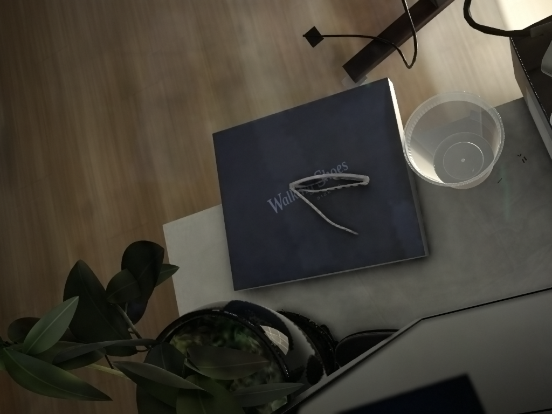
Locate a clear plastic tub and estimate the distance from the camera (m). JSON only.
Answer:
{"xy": [436, 163], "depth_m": 0.789}

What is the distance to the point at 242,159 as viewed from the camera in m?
0.891

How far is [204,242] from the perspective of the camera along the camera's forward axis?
3.084ft

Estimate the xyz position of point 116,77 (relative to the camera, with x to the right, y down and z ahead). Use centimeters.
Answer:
(-56.2, -45.6, 188.2)

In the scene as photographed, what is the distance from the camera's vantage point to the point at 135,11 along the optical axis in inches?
74.10

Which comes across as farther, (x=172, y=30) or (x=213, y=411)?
(x=172, y=30)

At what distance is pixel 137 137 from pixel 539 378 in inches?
67.68

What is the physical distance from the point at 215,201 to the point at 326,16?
64.5 cm

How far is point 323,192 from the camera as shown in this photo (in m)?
0.825

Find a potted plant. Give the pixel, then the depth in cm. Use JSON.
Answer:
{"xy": [246, 374], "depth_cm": 55.2}

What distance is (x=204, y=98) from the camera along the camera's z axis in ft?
5.628

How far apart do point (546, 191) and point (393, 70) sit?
0.822 metres

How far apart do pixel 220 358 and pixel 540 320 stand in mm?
315

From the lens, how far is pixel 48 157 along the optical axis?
1975 mm

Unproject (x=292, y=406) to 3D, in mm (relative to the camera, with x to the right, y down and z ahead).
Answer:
(10, 116, 310)

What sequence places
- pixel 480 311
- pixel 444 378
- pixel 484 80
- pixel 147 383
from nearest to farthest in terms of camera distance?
pixel 444 378, pixel 147 383, pixel 480 311, pixel 484 80

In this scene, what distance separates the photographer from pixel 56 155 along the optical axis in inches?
77.12

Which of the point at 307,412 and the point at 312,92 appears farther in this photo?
the point at 312,92

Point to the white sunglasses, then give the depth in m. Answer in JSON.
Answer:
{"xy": [318, 178], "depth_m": 0.805}

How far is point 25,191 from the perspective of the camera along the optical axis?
2006 mm
